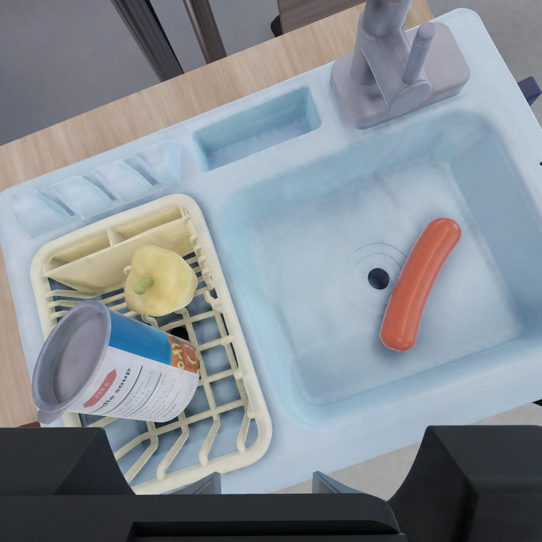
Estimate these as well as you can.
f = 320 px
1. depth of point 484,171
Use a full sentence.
Seen from the camera, point 484,171 lies at a depth of 242 millimeters.
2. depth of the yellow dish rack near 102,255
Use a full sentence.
Seen from the camera, the yellow dish rack near 102,255 lies at a depth of 231 millimeters.
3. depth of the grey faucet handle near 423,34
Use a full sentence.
Seen from the camera, the grey faucet handle near 423,34 lies at a depth of 145 millimeters.
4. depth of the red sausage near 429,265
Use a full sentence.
Seen from the camera, the red sausage near 429,265 lies at a depth of 242 millimeters.
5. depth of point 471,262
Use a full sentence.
Seen from the camera, point 471,262 lies at a depth of 266 millimeters.
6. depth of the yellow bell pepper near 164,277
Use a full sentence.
Seen from the camera, the yellow bell pepper near 164,277 lies at a depth of 205 millimeters.
